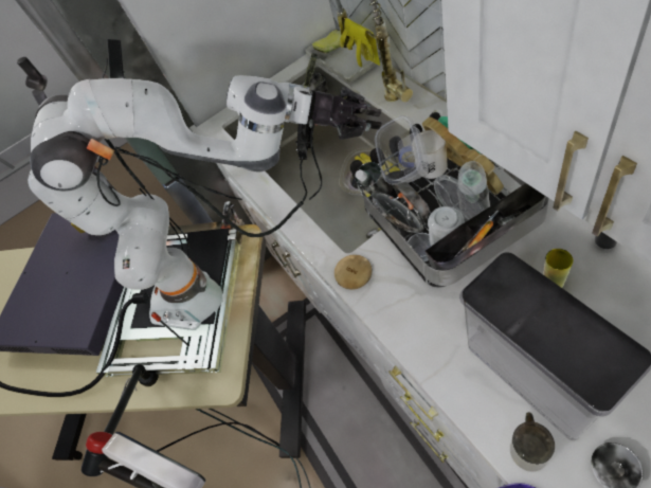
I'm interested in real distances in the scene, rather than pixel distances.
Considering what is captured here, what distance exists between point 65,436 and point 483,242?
1.922 meters

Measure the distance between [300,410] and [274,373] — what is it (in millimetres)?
223

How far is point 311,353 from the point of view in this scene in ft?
7.181

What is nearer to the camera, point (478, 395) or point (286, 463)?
point (478, 395)

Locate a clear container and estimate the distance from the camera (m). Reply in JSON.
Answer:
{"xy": [398, 139], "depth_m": 1.264}

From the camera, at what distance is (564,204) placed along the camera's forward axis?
0.784 meters

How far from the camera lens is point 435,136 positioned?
1.240 metres

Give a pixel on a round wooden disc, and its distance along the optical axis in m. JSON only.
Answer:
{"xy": [351, 276], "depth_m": 1.252}

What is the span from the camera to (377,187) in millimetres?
1224

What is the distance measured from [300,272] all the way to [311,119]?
2.496 feet

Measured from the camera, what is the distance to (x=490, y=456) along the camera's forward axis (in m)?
0.982

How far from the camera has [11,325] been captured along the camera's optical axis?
154.9 centimetres

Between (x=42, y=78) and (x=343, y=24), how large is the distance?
2.788 feet

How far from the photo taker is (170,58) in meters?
1.513

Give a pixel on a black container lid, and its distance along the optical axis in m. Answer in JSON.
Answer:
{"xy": [550, 333], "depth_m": 0.820}

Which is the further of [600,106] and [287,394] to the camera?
[287,394]

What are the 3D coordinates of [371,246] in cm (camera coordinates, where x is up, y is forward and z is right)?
(-0.5, 129.9, 11.7)

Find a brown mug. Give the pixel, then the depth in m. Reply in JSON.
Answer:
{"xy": [536, 456], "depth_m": 0.887}

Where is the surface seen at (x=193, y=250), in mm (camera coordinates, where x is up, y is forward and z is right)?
(-19, 1616, -421)

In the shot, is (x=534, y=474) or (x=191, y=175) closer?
(x=534, y=474)

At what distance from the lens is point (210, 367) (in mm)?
1397
